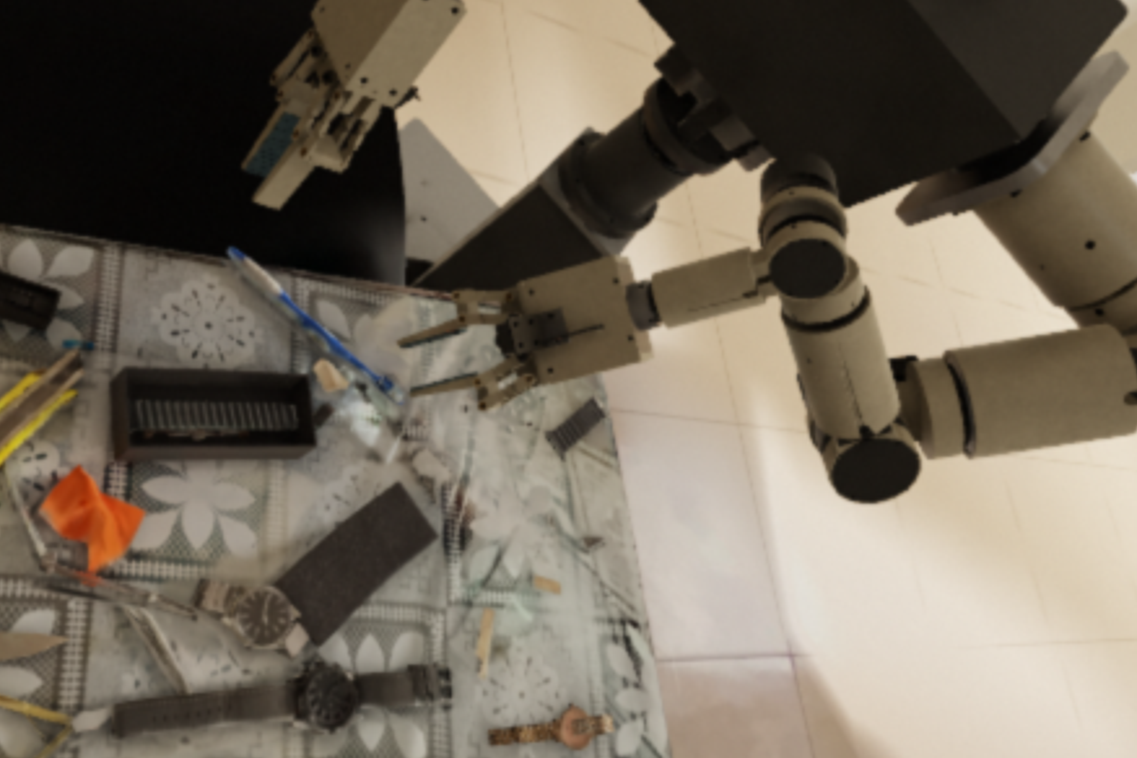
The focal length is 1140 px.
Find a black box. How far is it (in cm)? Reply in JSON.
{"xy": [245, 385], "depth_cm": 89.4}
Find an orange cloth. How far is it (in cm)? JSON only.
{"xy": [110, 515], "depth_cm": 78.9}
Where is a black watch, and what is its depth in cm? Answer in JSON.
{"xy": [312, 694], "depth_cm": 81.5}
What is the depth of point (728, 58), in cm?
106.4
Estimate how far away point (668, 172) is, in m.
1.276
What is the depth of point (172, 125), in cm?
131.3
